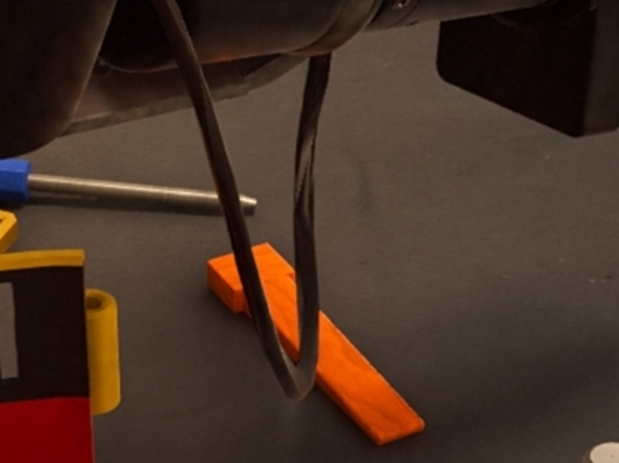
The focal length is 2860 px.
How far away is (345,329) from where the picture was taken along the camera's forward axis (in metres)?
0.769

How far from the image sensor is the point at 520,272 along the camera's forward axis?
79.2 centimetres

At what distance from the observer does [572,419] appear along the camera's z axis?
0.734 meters

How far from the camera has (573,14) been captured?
636 mm

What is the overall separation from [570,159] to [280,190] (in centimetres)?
8.7

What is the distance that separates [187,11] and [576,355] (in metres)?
0.230

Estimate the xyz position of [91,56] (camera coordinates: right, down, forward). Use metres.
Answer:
(-0.043, -0.034, 0.559)

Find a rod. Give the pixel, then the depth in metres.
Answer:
(5, 178), 0.817 metres

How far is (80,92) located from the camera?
56.8 cm

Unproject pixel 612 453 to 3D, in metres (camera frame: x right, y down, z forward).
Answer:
(0.070, 0.051, 0.666)

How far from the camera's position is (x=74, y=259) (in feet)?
2.106

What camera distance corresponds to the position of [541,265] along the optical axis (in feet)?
2.610

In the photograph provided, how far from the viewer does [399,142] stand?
0.853 metres

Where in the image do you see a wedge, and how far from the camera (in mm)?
(367,386), 738 mm

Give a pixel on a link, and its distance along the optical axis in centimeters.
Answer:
[0, 222], 80.4 centimeters

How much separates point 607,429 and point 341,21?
182mm

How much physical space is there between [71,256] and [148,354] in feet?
0.397
